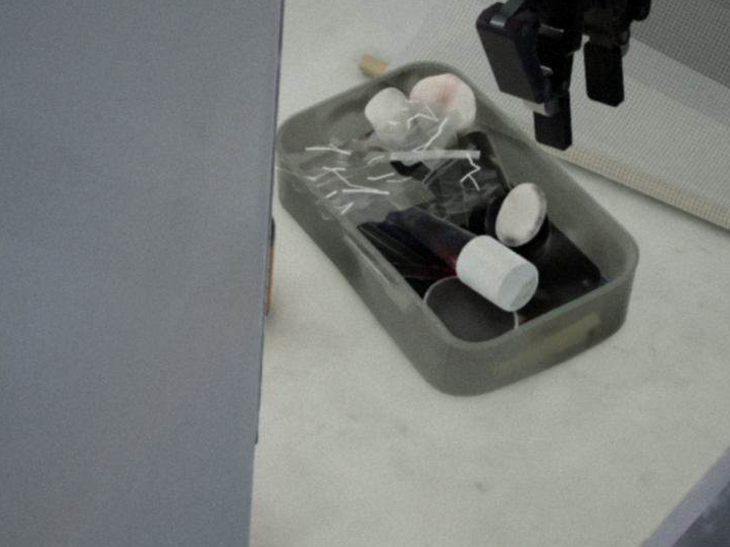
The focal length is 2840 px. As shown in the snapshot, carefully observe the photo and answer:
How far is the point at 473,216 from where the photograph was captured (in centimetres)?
174.2

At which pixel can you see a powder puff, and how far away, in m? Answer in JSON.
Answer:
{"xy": [515, 221], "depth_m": 1.698}

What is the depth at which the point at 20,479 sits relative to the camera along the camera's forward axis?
0.73 m

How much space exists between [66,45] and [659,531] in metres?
1.00

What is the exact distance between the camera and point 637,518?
1602mm

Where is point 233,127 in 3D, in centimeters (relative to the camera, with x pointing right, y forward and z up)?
(-3.4, 73.5, 3.8)

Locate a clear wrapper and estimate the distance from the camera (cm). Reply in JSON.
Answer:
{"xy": [425, 138], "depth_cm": 174.4}

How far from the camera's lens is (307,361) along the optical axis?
1.67 meters

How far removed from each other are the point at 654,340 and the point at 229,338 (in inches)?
36.54

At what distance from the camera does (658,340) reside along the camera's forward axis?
1.70 metres

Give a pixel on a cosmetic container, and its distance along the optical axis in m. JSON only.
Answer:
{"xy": [493, 281], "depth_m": 1.637}

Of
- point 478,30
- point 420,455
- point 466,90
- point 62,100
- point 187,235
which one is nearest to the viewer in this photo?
point 62,100

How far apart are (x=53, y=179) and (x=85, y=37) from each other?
0.128 ft

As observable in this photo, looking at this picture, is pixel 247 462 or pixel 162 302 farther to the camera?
pixel 247 462

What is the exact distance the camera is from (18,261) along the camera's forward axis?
67.5cm

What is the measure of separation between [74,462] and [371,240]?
3.161 feet

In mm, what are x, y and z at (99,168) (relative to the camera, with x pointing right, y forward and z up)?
(-64, 686, 25)

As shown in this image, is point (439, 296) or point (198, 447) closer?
point (198, 447)

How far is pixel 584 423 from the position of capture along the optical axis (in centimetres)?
165.0

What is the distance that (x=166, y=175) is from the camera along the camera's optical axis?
0.72 m
